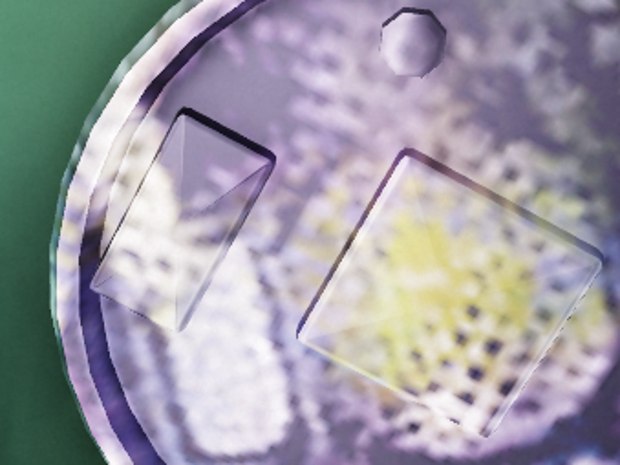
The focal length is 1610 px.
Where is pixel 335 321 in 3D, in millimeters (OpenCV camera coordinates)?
(1, 5, 90)

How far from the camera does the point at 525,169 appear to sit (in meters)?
0.088

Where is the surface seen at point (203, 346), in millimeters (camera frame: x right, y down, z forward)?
(-6, 7, 93)

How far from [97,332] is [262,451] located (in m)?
0.012

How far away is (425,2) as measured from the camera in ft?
0.279

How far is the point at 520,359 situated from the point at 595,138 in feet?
0.043

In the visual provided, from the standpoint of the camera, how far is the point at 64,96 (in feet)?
0.309

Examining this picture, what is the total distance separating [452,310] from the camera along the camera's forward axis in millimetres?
89

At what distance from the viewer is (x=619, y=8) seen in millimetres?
84

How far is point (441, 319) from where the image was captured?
9.0 centimetres

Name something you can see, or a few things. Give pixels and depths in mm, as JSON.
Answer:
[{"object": "round purple disc", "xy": [602, 293], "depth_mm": 90}]

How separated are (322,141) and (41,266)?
0.068 ft

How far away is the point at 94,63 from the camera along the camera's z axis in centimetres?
9.3

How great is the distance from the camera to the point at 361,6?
3.36 inches

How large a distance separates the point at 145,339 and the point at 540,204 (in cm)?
2.4
